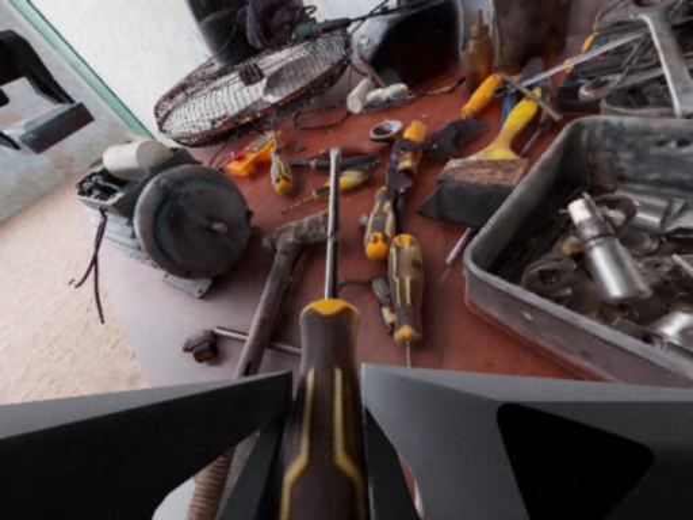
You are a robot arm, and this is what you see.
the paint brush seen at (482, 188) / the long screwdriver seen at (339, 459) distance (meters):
0.25
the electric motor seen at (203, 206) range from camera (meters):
0.25
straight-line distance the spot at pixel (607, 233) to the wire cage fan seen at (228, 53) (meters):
0.64
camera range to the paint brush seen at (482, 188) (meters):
0.24
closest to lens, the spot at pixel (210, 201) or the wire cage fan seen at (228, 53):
spot at pixel (210, 201)
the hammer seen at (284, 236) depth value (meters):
0.27
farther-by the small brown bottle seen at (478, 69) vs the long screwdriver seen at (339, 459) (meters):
0.30
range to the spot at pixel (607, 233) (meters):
0.15
